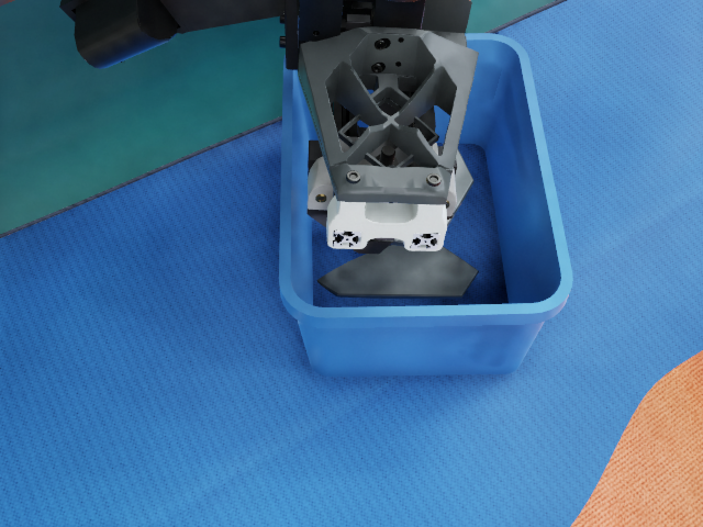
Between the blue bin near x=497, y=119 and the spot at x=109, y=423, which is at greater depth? The blue bin near x=497, y=119.
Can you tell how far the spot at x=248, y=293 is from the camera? 445 mm.
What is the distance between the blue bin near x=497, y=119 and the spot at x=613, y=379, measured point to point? 157 mm.
